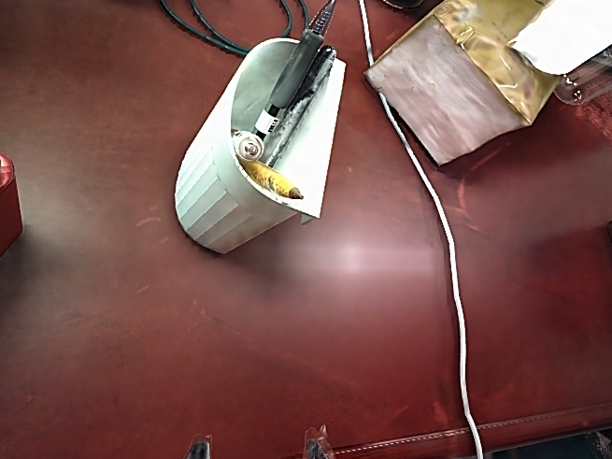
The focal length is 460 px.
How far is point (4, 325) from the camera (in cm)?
21.3
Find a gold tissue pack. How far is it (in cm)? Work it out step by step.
Location: (470, 35)
Opposite edges: (440, 3), (535, 117)
Size in the image = √((535 - 440)² + (117 - 3)²) = 148 px
Physical size ≈ 10.0 cm
Distance from the camera = focal length × physical size / size in the image = 460 × 10.0 / 148 = 31.1 cm
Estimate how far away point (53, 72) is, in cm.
26.9
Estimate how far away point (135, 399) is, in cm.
22.3
